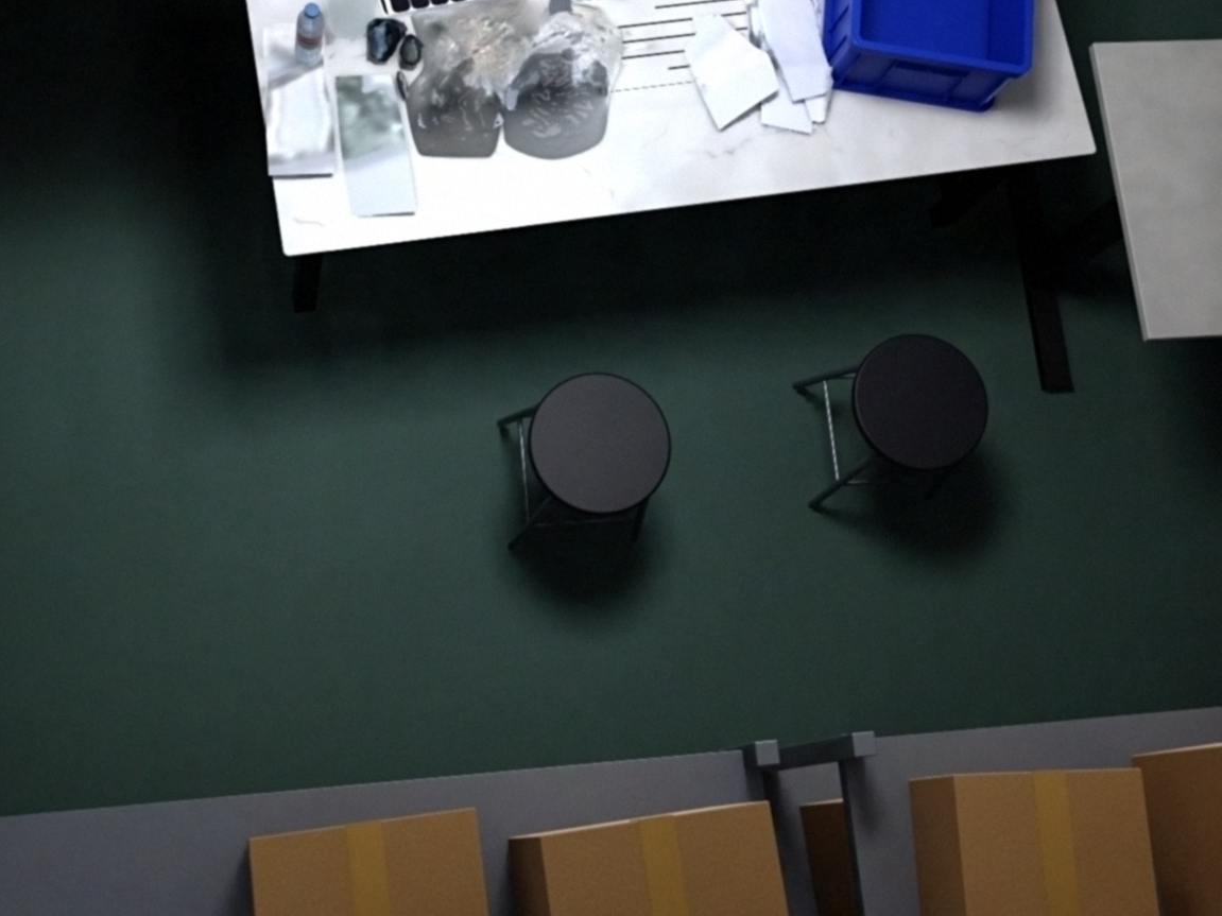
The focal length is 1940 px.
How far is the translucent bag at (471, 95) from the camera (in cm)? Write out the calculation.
True size ≈ 35.2 cm
Edge pixels: (468, 157), (478, 1)
Size in the image = sqrt((478 - 468)^2 + (157 - 1)^2) = 156 px
Distance = focal length * true size / size in the image = 1940 * 35.2 / 156 = 437.7 cm
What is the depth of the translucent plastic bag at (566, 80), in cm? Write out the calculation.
True size ≈ 20.4 cm
Edge pixels: (519, 68), (610, 91)
Size in the image = sqrt((610 - 519)^2 + (91 - 68)^2) = 94 px
Distance = focal length * true size / size in the image = 1940 * 20.4 / 94 = 421.0 cm
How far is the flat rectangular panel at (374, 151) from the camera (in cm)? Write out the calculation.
True size ≈ 31.1 cm
Edge pixels: (362, 75), (384, 214)
Size in the image = sqrt((384 - 362)^2 + (214 - 75)^2) = 141 px
Distance = focal length * true size / size in the image = 1940 * 31.1 / 141 = 427.9 cm
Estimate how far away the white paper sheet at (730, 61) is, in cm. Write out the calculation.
True size ≈ 15.7 cm
Edge pixels: (695, 78), (759, 48)
Size in the image = sqrt((759 - 695)^2 + (78 - 48)^2) = 71 px
Distance = focal length * true size / size in the image = 1940 * 15.7 / 71 = 429.0 cm
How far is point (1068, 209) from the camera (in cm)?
510.5
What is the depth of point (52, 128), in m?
4.753
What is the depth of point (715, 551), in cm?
468.3
